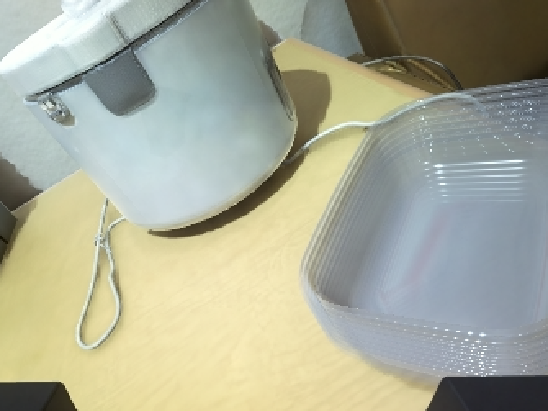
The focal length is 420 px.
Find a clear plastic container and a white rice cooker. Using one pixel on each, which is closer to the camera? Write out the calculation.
Clear plastic container: at (458, 167), depth ≈ 32.4 cm
White rice cooker: at (190, 161), depth ≈ 41.8 cm
Comparison: 32.4 < 41.8
Closer: clear plastic container
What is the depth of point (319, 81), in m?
0.63
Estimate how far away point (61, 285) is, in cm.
56.3
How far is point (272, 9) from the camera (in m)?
0.82
